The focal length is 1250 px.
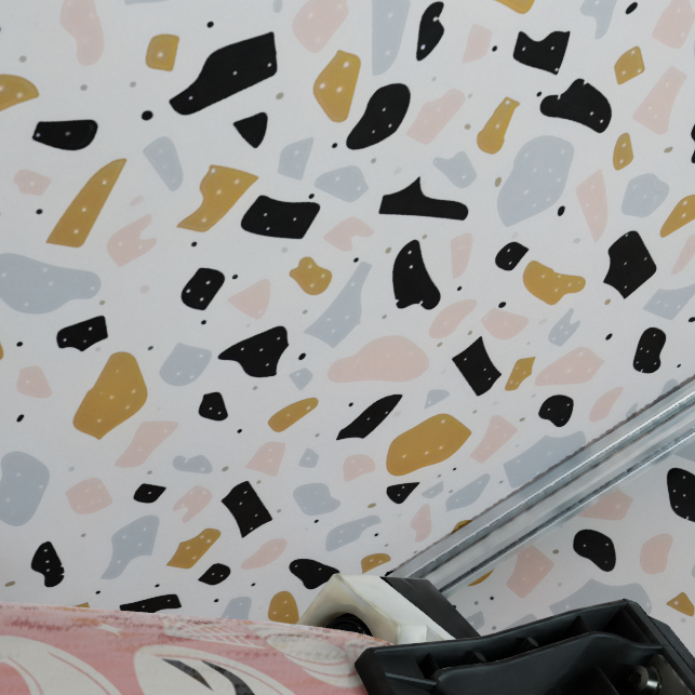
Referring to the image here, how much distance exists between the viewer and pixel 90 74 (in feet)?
1.937

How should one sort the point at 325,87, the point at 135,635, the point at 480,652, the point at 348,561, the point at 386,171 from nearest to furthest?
1. the point at 135,635
2. the point at 480,652
3. the point at 325,87
4. the point at 386,171
5. the point at 348,561

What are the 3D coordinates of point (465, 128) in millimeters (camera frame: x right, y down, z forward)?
(67, -124, 715)

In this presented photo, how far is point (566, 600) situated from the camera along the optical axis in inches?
37.30

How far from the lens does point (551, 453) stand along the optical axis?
96.3 centimetres

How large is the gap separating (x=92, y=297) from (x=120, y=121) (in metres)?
0.107

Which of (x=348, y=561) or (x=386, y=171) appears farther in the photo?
(x=348, y=561)

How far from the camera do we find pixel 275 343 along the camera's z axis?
758 millimetres

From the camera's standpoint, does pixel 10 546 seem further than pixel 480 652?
Yes

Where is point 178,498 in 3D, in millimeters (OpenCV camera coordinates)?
(-110, 99, 810)

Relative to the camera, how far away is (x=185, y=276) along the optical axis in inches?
27.32

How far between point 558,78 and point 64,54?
28.9 cm

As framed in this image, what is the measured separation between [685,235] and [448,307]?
184mm

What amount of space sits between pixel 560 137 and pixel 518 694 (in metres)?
0.554

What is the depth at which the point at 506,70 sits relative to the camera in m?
0.701

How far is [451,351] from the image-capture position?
834mm

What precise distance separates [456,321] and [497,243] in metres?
0.061

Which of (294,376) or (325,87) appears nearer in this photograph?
(325,87)

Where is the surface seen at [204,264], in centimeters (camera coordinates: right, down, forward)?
(-7.9, -4.6, 69.5)

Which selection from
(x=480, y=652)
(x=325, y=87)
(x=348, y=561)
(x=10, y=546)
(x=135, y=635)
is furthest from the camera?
(x=348, y=561)

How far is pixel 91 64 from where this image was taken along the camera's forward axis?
58.7cm

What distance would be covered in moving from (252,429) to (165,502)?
75mm

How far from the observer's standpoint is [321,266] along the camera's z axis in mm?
734
